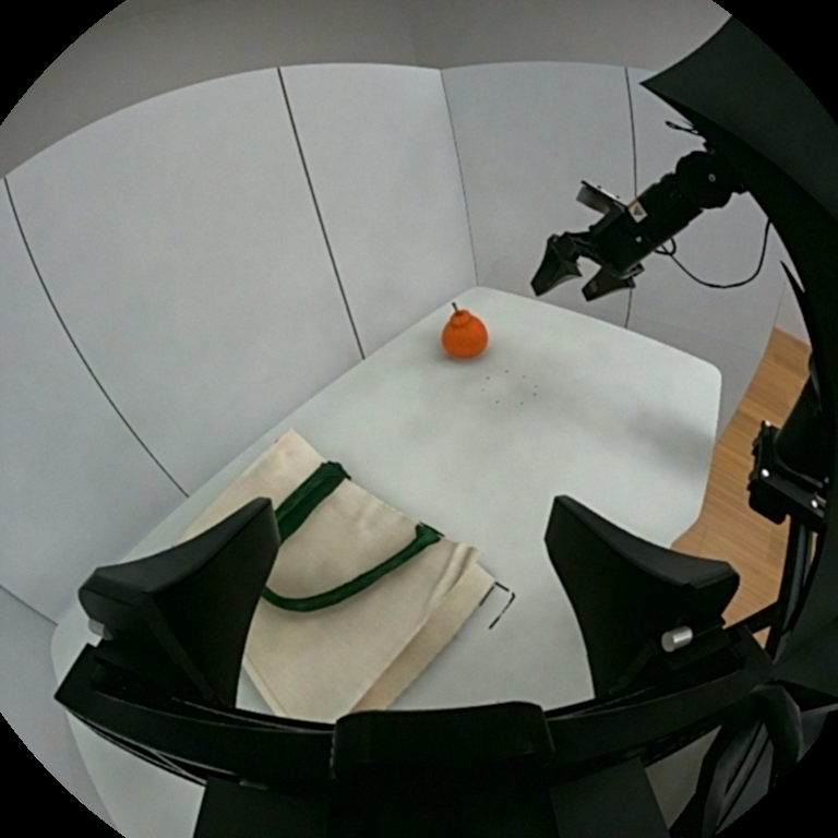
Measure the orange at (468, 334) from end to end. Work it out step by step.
Physical size ≈ 7.8 cm
Edges: (444, 326), (487, 341)
Size in the image = √((487 − 444)² + (341 − 326)²) = 46 px
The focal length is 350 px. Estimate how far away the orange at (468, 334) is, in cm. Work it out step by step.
Depth = focal length × physical size ÷ size in the image = 350 × 7.8 ÷ 46 = 59.3 cm
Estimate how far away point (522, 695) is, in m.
0.244
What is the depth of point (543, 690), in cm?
24.3
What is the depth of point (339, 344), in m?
0.603
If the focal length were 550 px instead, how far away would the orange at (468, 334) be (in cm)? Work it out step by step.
Depth = focal length × physical size ÷ size in the image = 550 × 7.8 ÷ 46 = 93.3 cm
